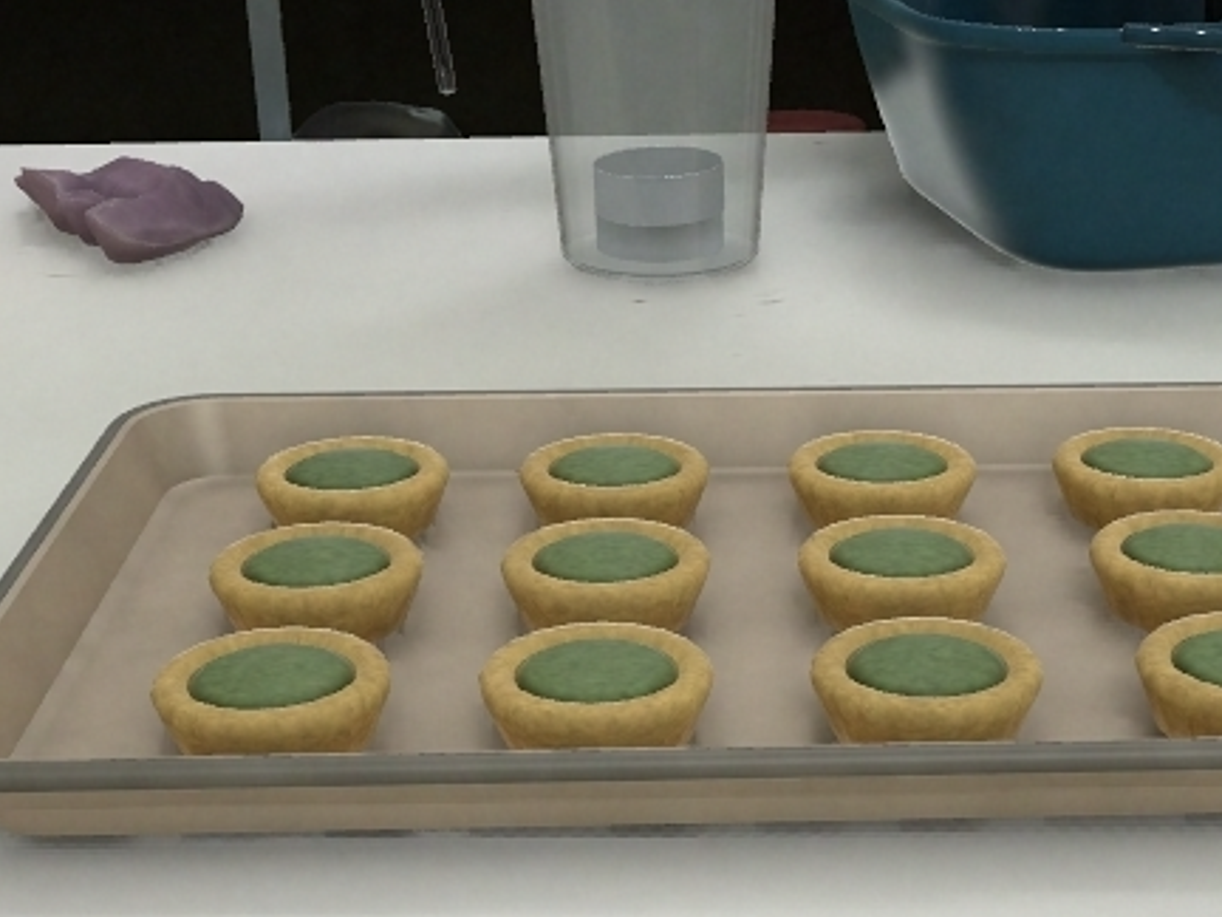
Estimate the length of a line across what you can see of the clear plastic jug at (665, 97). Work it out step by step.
Real size: about 8.0 cm
Endpoints: (543, 97), (769, 97)
Apparent size = 769 - 543 = 226 px
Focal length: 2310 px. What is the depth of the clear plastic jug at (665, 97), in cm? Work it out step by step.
Depth = focal length * real size / apparent size = 2310 * 8.0 / 226 = 81.8 cm
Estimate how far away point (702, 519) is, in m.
0.611
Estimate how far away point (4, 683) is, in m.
0.490
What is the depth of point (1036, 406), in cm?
64.5
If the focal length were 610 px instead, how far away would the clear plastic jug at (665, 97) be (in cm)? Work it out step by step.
Depth = focal length * real size / apparent size = 610 * 8.0 / 226 = 21.6 cm
